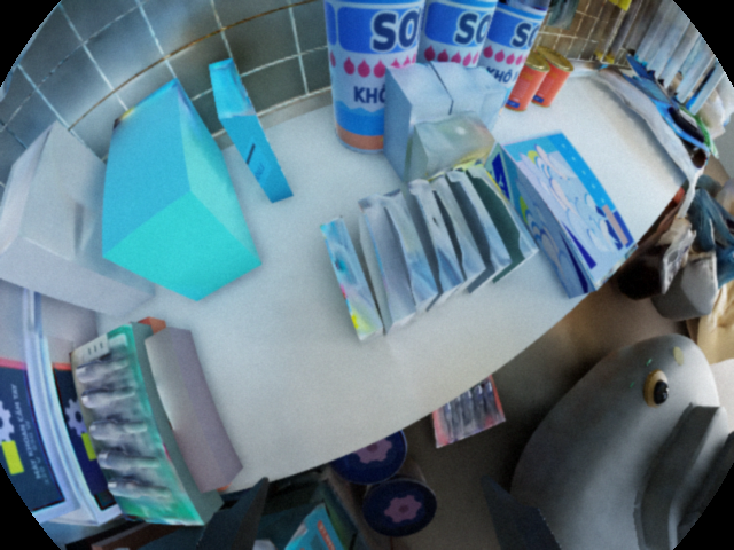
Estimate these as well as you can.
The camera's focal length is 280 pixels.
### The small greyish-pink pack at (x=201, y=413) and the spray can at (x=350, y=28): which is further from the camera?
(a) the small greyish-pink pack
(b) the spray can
a

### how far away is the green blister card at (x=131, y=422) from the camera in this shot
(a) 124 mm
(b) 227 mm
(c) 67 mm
a

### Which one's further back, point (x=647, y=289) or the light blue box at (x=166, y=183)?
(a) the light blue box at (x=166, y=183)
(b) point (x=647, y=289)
b

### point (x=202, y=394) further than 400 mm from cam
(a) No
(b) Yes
a

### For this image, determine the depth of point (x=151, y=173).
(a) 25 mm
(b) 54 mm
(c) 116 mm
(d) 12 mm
c

